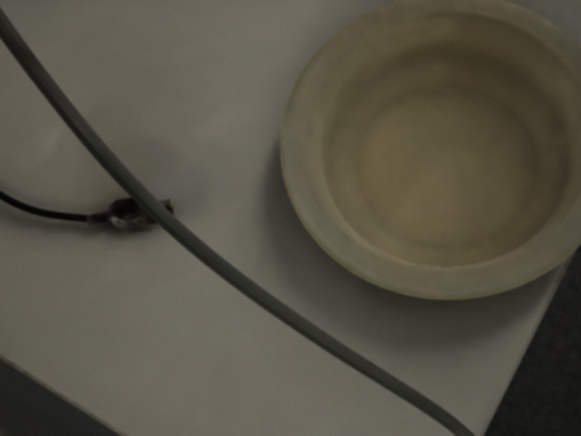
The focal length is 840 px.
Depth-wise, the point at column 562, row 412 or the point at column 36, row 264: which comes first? The point at column 36, row 264.
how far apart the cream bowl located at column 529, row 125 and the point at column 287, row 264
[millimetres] 143 millimeters.
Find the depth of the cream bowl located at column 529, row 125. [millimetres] 430 millimeters.
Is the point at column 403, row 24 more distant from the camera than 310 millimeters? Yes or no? Yes.
